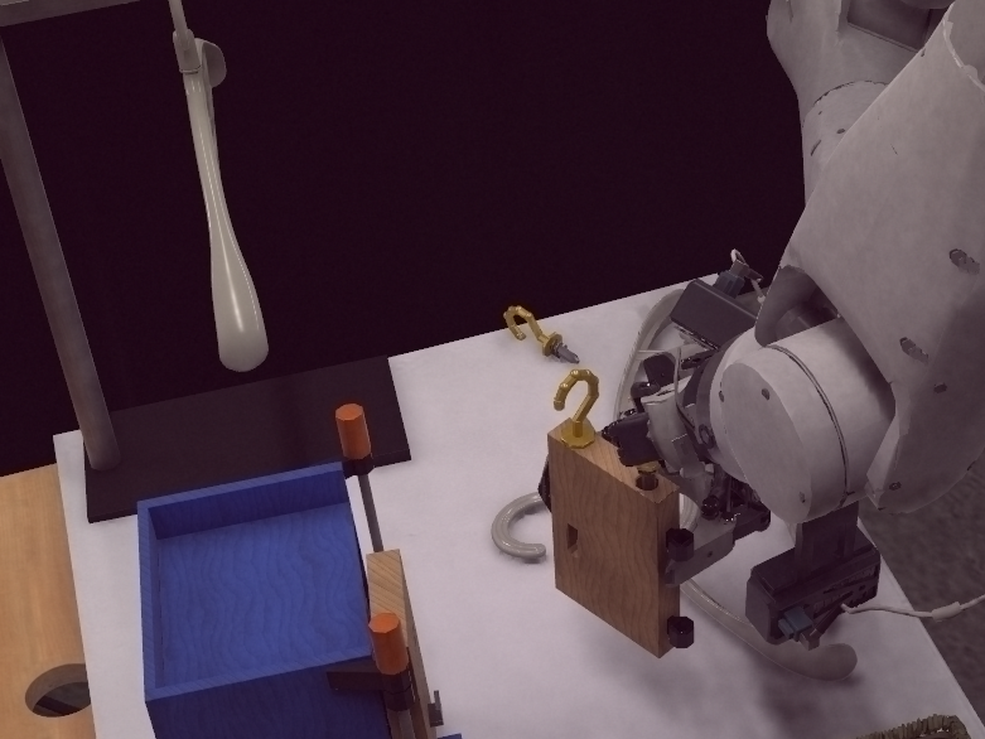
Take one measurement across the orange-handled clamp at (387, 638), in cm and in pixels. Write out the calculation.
Physical size ~ 3.2 cm
Edge pixels: (382, 613), (395, 674)
Apparent size = sqrt((395 - 382)**2 + (674 - 613)**2) = 62 px
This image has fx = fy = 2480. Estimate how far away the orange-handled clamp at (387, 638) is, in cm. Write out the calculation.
Depth = focal length * physical size / apparent size = 2480 * 3.2 / 62 = 128.0 cm
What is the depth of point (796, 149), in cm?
286.4
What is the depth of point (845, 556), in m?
1.214
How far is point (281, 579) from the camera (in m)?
1.345
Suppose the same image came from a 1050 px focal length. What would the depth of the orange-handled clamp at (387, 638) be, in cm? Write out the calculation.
Depth = focal length * physical size / apparent size = 1050 * 3.2 / 62 = 54.2 cm
